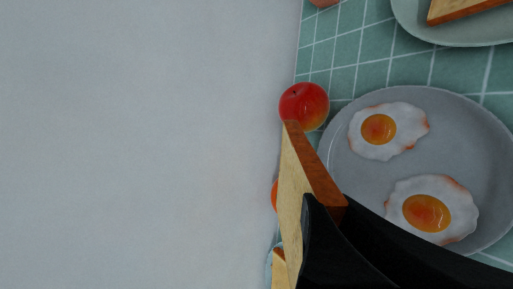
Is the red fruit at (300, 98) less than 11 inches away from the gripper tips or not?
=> yes
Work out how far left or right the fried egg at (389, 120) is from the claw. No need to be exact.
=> right 4 inches
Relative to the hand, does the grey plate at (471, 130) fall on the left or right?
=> right
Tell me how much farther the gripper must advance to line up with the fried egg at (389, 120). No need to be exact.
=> 5 inches
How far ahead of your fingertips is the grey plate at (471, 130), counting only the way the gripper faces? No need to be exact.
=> 3 inches
